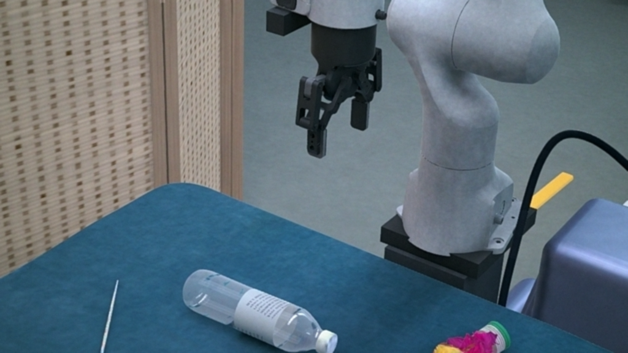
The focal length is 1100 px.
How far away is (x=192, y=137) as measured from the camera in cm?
252.4

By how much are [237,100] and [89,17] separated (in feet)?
2.627

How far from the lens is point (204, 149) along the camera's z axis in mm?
2685

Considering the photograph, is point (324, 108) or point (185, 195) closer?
point (324, 108)

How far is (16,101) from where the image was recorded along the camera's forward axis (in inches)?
80.65

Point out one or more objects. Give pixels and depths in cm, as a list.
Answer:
- clear water bottle (232,305): 147.9 cm

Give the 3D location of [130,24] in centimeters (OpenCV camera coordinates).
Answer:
(-35.9, -29.9, 216.3)

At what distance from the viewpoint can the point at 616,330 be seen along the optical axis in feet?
5.470

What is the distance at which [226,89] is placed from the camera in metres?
2.825

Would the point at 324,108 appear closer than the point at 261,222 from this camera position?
Yes

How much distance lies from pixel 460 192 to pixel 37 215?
95.2 centimetres

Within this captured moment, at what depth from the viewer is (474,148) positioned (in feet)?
5.205

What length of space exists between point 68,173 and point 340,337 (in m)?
0.898

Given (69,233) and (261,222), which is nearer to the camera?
(261,222)

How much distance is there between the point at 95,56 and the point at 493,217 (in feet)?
2.905

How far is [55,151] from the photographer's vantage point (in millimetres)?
2156

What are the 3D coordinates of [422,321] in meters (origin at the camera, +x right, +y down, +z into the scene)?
(0.153, 0.203, 1.546)

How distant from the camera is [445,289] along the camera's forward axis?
161.6 cm
